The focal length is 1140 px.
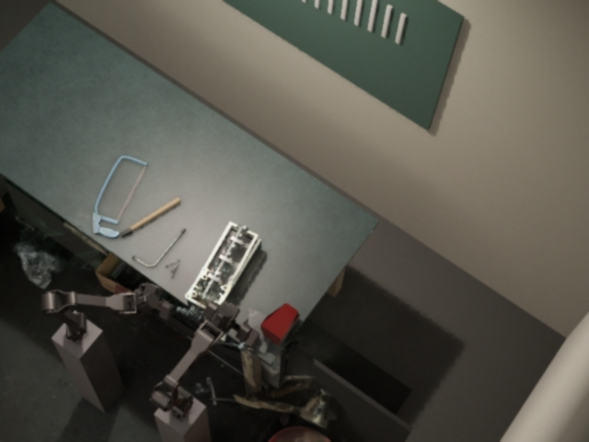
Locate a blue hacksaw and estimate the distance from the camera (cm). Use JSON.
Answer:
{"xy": [98, 230], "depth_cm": 452.1}

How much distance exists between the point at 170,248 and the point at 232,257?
10.30 inches

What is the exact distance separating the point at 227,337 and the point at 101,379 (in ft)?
1.88

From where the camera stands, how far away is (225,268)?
442.0 cm

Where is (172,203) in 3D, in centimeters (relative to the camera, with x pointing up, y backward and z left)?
(7.2, -456.9, 49.0)

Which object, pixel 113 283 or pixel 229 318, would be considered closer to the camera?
pixel 229 318

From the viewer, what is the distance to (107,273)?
5.09 metres

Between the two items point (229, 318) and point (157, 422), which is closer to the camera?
point (229, 318)

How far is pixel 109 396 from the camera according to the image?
16.401ft

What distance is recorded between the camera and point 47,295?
4.01m

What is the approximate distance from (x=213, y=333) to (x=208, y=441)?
0.97 meters

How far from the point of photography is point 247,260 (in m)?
4.41

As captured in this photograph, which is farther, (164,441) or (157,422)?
(164,441)

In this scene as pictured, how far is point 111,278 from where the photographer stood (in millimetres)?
5125

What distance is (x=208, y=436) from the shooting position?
4703 mm

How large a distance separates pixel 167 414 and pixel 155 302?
45.2 cm

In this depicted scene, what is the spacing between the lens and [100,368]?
464.6cm

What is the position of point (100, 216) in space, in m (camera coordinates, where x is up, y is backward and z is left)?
(0.017, -4.545, 0.774)
